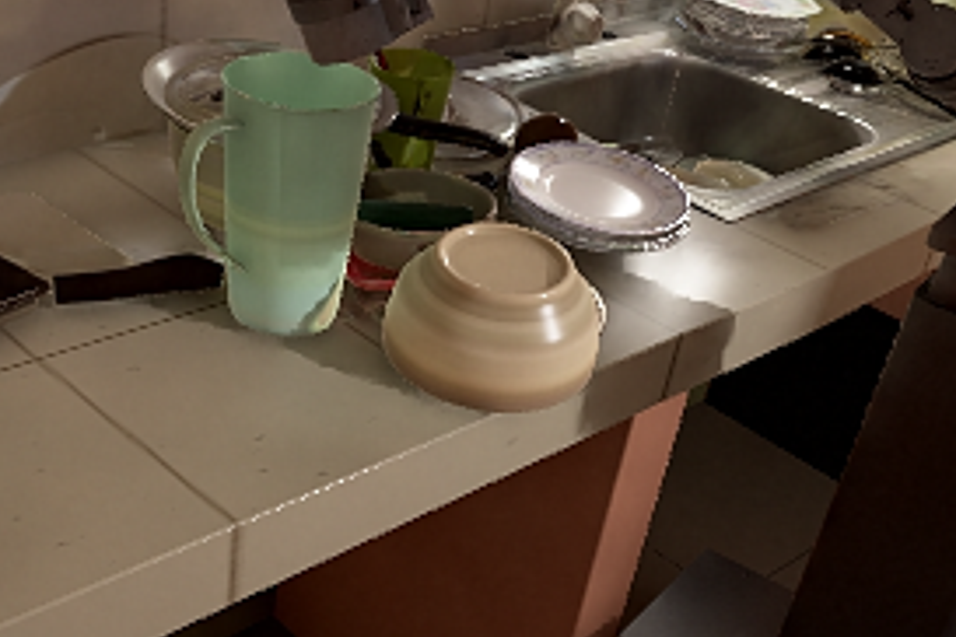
Q: How wide does the beige bowl near x=537, y=348 measure?
A: About 181mm.
Q: closer one? the white round plate near x=597, y=201 / the beige bowl near x=537, y=348
A: The beige bowl.
Q: Longest side of the mint green jug — how long?
A: About 230mm.
Q: What is the distance between the beige bowl near x=537, y=348 and the white round plate near x=597, y=201, measured point to point?
A: About 386mm.
